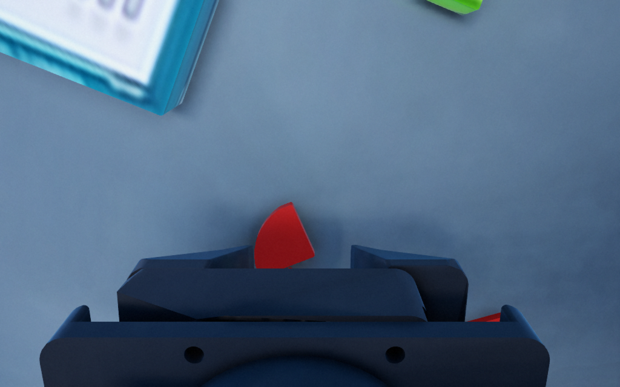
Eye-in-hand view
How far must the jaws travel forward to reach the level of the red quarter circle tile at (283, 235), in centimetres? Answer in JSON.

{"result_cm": 1.3}

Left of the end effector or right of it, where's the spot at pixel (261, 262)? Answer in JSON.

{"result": "left"}

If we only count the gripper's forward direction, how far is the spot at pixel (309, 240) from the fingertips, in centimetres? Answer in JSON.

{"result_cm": 1.5}

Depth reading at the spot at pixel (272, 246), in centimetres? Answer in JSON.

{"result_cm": 22.5}

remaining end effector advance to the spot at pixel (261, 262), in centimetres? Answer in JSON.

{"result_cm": 1.3}

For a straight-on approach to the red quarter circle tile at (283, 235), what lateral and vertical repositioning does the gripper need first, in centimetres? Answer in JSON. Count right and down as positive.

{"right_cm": -0.8, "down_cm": -0.5}

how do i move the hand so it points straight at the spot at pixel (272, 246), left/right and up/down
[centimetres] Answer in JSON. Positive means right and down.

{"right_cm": -1.3, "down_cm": 0.0}

